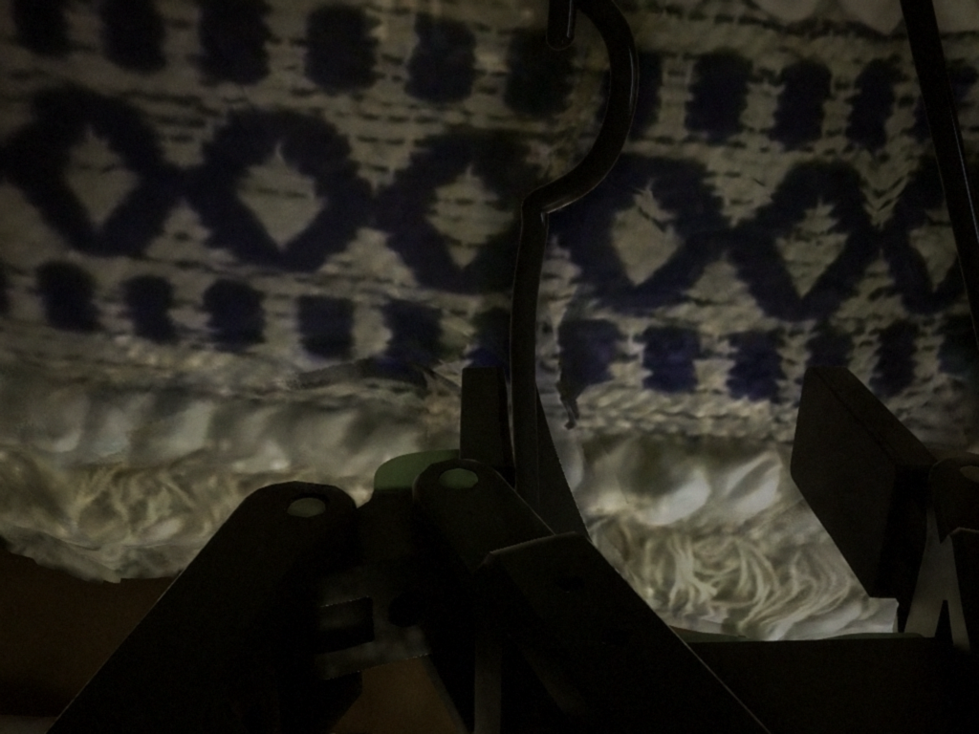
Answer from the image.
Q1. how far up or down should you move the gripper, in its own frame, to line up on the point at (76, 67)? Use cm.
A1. 5.2 cm up

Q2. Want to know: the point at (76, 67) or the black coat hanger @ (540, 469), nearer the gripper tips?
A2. the black coat hanger @ (540, 469)

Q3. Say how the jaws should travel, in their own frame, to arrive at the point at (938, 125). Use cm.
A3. 7.3 cm to the right, then 4.1 cm up, then 6.1 cm forward

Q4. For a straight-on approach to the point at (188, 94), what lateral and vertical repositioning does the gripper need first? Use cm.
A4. 9.3 cm to the left, then 4.6 cm up

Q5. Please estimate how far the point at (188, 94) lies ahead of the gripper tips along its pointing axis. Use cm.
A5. approx. 7.6 cm

